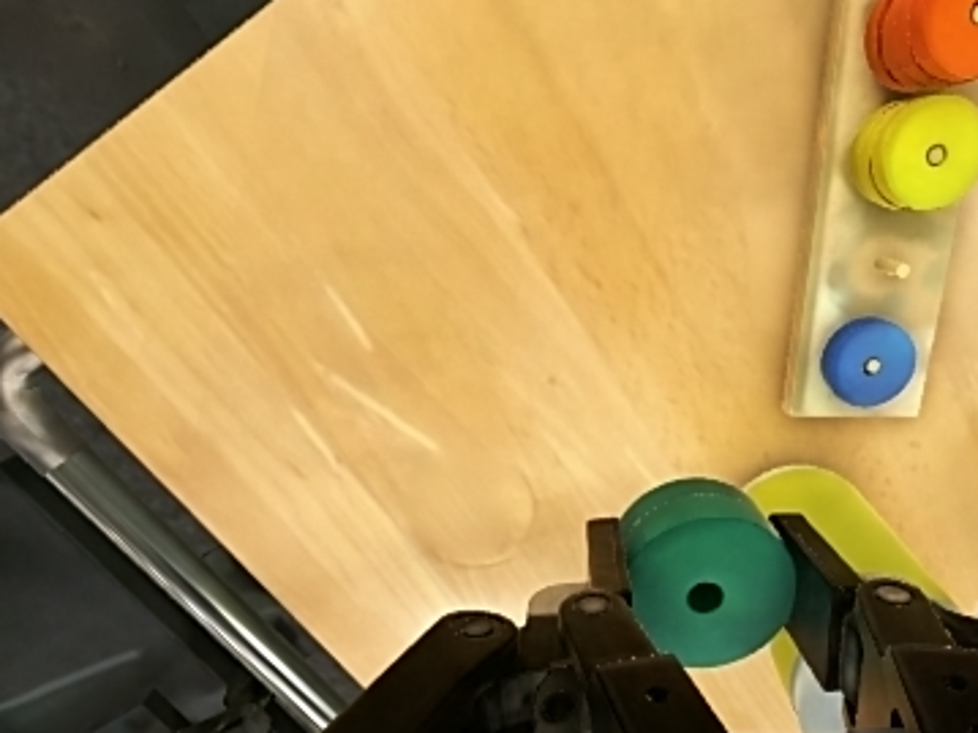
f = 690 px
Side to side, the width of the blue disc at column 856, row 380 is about 3.7cm.
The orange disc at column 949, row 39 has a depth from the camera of 21.7cm.
